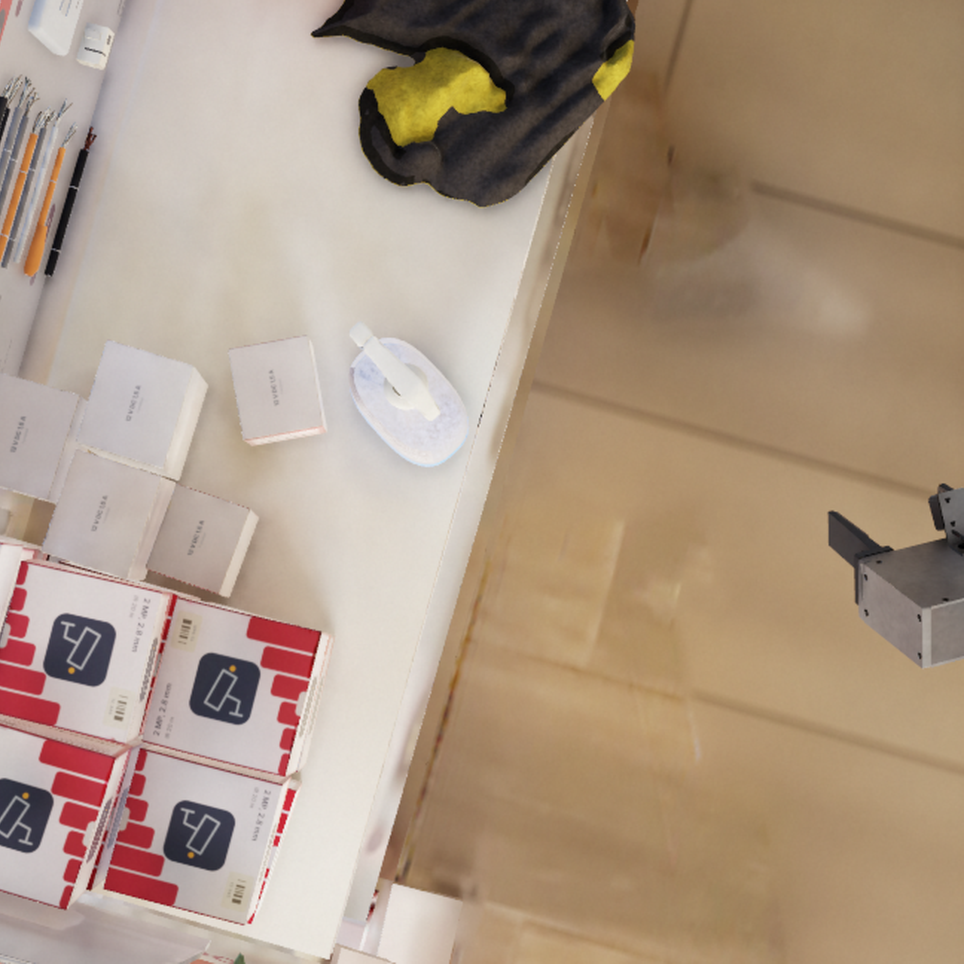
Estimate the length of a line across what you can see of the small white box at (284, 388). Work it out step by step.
Real size: about 5.9 cm
Opposite edges: (236, 397), (319, 383)
Size in the image = sqrt((319 - 236)^2 + (397 - 383)^2) = 84 px
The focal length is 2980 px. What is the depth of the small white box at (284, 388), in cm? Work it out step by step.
Distance from the camera = focal length * real size / size in the image = 2980 * 5.9 / 84 = 209.3 cm
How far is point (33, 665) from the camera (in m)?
1.903
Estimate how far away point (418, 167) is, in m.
2.173
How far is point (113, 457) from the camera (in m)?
2.117
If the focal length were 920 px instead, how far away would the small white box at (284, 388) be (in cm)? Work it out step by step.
Distance from the camera = focal length * real size / size in the image = 920 * 5.9 / 84 = 64.6 cm
